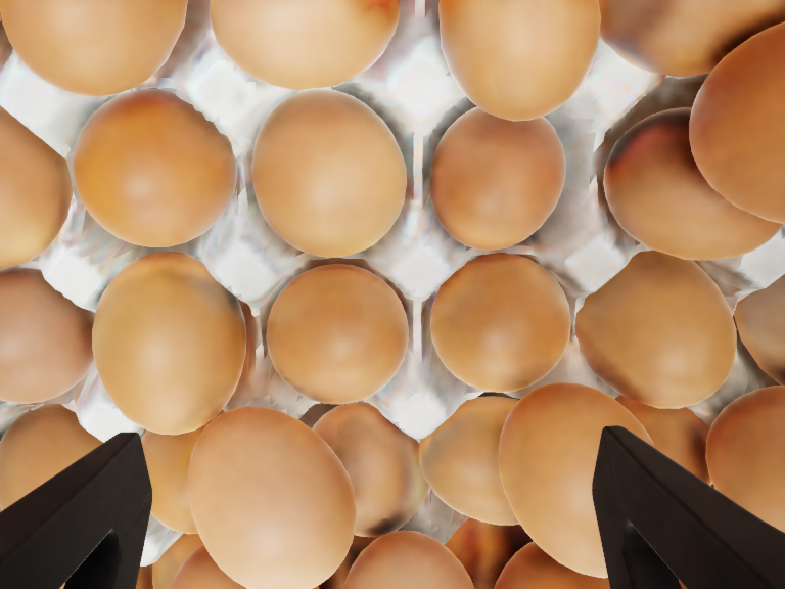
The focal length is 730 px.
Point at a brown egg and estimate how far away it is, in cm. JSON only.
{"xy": [339, 161], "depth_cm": 18.5}
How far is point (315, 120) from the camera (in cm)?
18.9
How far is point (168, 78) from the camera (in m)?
0.19
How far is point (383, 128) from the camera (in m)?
0.20
